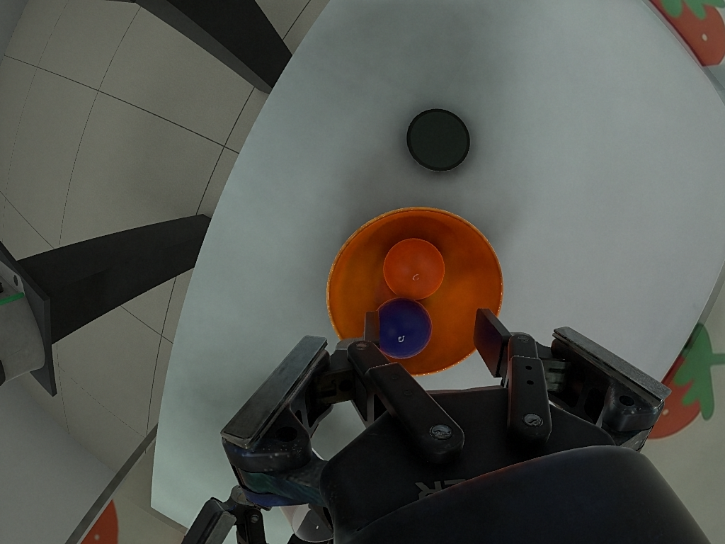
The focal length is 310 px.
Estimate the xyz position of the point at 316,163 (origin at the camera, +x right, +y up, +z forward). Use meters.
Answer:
(-0.034, 0.082, 0.226)

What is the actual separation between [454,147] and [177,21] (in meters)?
0.512

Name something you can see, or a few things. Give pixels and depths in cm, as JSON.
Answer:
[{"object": "black cap", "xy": [429, 134], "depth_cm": 20.5}, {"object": "blue ball", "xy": [415, 323], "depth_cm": 19.5}, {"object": "orange ball", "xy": [413, 275], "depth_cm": 19.6}]

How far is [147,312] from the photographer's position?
1.082m

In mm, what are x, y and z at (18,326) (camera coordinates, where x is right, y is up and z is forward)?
(-460, -72, 234)

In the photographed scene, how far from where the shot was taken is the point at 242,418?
74 mm

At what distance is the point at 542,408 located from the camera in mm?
71

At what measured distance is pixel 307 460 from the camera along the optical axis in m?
0.072

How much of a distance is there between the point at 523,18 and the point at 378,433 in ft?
1.017

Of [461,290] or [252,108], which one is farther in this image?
[252,108]

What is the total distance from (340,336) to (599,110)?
29.2 centimetres

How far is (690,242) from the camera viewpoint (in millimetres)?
221

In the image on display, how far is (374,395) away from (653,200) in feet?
1.084

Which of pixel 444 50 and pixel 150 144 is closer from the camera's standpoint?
pixel 444 50

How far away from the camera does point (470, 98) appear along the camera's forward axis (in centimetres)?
20.7

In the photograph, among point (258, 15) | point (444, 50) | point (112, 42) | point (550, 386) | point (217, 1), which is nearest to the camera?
point (550, 386)

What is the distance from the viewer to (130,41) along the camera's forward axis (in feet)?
2.578

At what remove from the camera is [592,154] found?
210mm
